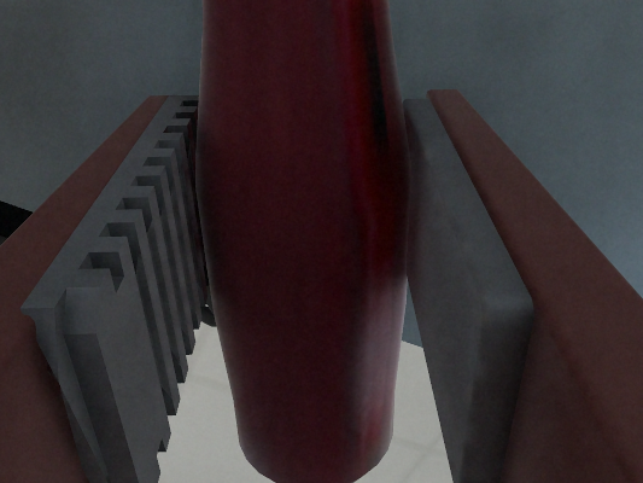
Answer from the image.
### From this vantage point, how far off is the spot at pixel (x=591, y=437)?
Looks like 2.8 centimetres.

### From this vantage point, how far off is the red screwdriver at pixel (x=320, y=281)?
Looks like 6.0 centimetres.

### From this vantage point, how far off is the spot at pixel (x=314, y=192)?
Looks like 5.6 centimetres.

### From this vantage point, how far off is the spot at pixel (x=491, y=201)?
Looks like 4.5 centimetres.

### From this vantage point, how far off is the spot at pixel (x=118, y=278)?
Looks like 4.0 centimetres.

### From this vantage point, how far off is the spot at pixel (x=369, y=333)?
Looks like 6.6 centimetres.

